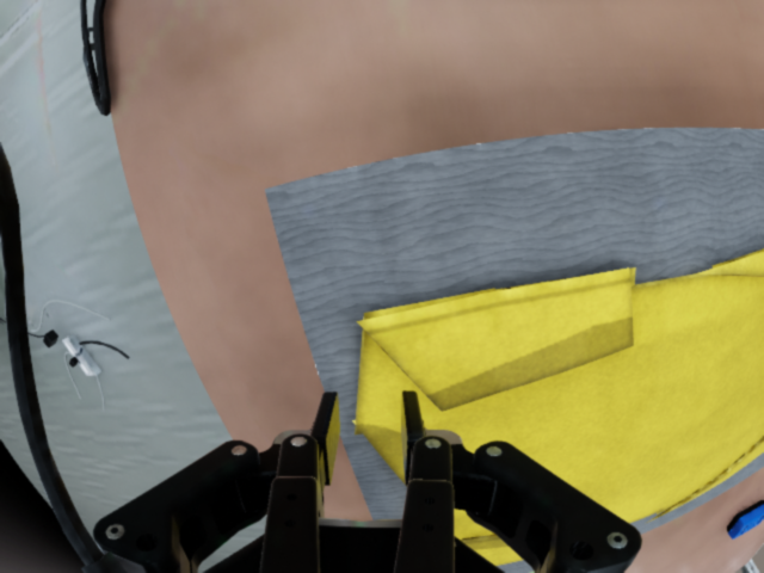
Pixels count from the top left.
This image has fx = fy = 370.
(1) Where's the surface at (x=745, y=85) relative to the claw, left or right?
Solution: right
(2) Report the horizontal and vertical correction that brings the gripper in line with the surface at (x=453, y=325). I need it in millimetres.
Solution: right 37; up 33
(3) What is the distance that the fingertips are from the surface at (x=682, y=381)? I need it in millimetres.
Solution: 200
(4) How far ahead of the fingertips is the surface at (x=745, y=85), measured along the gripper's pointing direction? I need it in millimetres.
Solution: 85
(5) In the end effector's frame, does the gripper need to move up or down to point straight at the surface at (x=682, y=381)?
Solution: down
